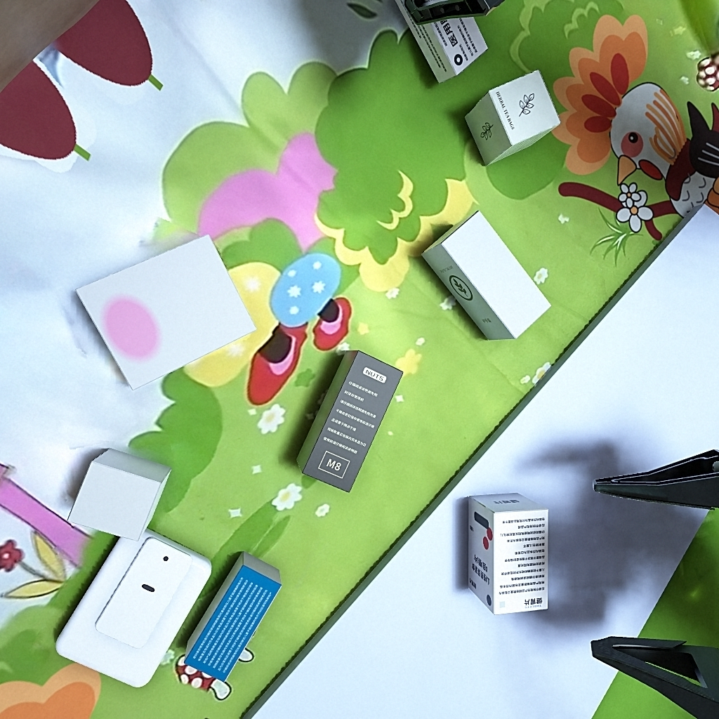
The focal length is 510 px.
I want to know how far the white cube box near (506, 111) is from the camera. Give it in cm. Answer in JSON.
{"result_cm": 34}
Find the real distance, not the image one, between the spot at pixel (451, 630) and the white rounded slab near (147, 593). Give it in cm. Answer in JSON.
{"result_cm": 21}
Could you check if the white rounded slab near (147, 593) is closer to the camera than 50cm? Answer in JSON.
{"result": true}
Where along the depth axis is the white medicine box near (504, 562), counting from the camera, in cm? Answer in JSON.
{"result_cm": 33}
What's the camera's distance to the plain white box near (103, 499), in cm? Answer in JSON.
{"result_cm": 29}
